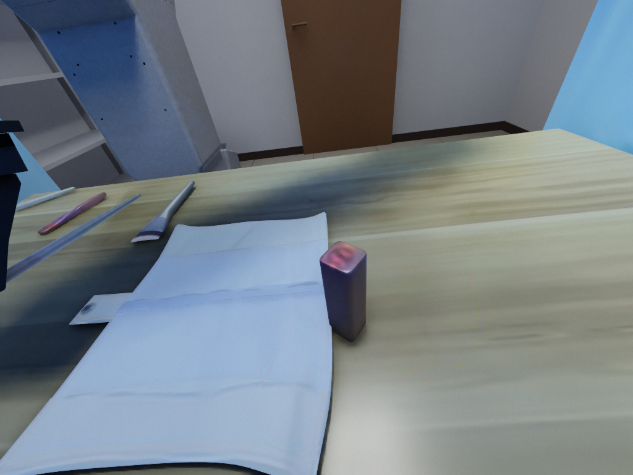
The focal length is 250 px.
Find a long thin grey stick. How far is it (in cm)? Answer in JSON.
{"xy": [44, 250], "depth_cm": 19.2}
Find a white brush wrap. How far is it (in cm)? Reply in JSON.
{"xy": [232, 376], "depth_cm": 16.3}
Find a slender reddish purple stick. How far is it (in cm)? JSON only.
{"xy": [83, 206], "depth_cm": 39.9}
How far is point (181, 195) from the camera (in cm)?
37.9
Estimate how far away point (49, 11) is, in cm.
38.9
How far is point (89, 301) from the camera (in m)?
0.236
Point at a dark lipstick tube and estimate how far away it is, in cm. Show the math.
Location: (347, 330)
Endpoints: (328, 322), (365, 316)
Size in pixels = sqrt((365 - 328)**2 + (322 - 316)**2) = 37 px
Physical size ~ 2.7 cm
Distance from the camera = focal length * physical size / size in pixels = 250 * 2.7 / 37 = 18.2 cm
